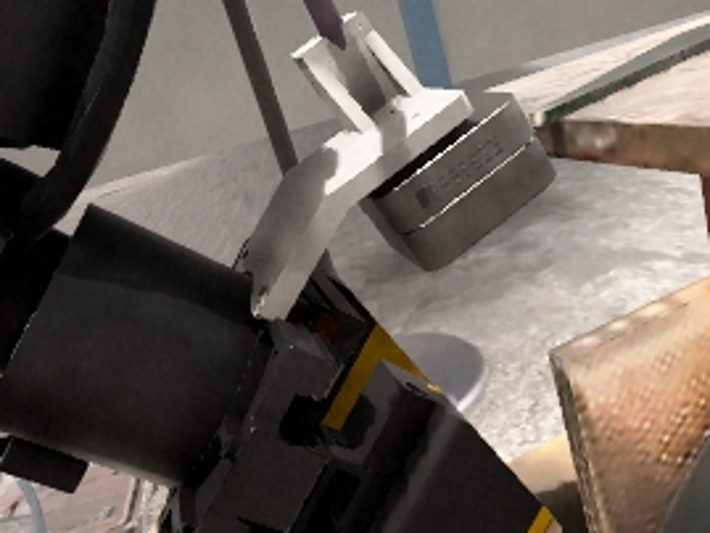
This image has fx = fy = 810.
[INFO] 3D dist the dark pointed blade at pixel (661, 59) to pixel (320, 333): 15.3 cm
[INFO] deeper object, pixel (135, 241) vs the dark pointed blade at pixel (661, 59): the dark pointed blade at pixel (661, 59)
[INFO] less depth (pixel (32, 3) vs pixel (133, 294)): pixel (32, 3)
